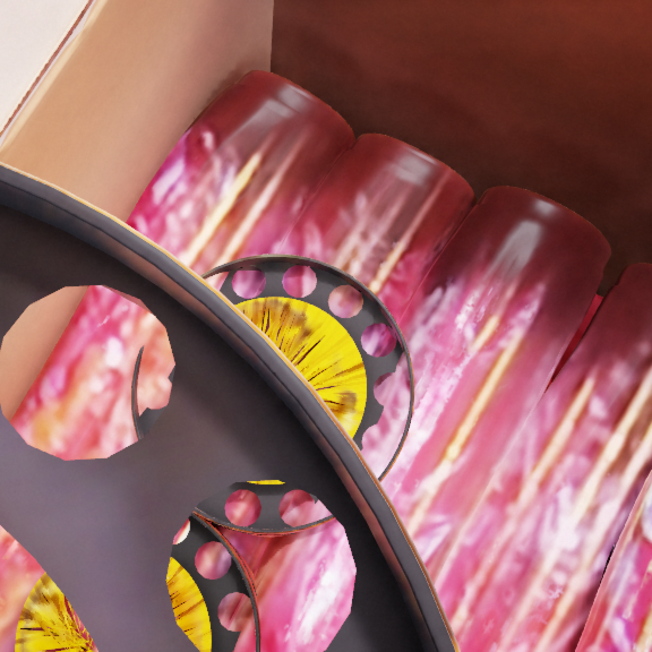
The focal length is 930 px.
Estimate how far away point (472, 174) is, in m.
0.679
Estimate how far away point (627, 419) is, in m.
0.509
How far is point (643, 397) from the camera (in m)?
0.512
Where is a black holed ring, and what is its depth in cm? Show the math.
Pixel: (138, 490)
Edges: (20, 545), (224, 296)
Apparent size = sqrt((224 - 20)^2 + (545 - 296)^2) = 322 px
True size: about 3.5 cm
Distance = focal length * true size / apparent size = 930 * 3.5 / 322 = 10.1 cm
